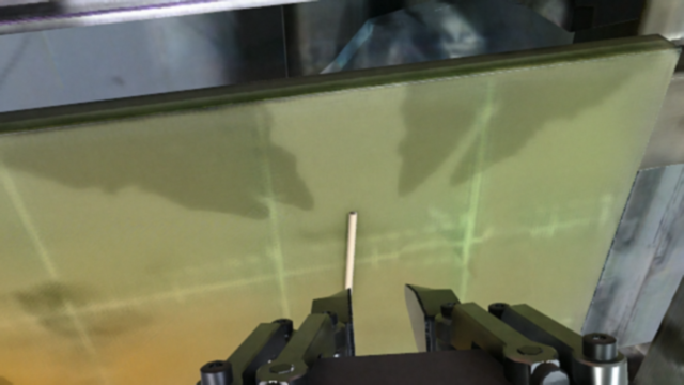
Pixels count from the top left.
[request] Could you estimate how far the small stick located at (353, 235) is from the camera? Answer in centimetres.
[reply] 28.4
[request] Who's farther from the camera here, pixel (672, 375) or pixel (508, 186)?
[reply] pixel (672, 375)
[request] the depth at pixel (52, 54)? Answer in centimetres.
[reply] 110.2
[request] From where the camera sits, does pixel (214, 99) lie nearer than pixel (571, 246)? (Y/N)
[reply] Y
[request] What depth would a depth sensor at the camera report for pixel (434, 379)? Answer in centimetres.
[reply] 12.5
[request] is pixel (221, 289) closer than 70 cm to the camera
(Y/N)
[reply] Y
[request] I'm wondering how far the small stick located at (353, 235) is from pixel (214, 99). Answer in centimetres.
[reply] 9.7
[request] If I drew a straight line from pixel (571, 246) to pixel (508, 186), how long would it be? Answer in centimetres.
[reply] 7.2
